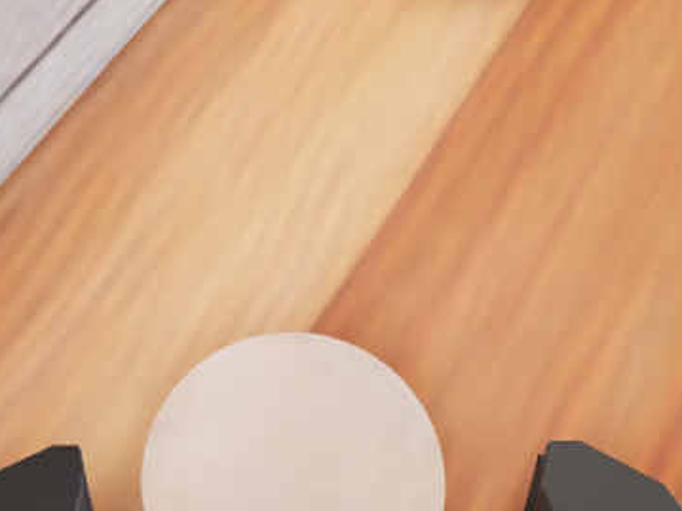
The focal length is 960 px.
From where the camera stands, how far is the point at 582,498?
9.0 cm

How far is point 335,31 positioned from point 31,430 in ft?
0.253

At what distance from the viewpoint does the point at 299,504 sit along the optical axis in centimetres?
8.9

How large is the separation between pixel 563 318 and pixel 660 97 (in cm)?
4.2

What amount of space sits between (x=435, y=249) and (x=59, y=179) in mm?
55

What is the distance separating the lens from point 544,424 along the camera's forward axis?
4.96 inches

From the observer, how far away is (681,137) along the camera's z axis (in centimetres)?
14.8

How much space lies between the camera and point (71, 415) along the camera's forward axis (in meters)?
0.122

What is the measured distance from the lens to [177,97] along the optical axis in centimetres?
14.5

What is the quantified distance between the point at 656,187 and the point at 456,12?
0.042 meters

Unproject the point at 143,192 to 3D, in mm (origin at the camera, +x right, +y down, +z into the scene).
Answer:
(-29, -9, 138)

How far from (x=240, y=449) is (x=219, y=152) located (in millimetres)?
61

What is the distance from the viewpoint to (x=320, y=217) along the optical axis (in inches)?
5.42

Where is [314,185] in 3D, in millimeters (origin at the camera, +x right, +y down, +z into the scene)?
(-4, -10, 140)

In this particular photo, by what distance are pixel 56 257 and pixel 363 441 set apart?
0.198 feet

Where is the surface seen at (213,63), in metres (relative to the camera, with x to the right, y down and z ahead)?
(-0.020, -0.030, 0.149)

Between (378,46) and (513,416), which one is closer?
(513,416)

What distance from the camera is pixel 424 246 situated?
0.137 meters

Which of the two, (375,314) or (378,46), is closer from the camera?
(375,314)

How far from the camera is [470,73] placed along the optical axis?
0.151 m
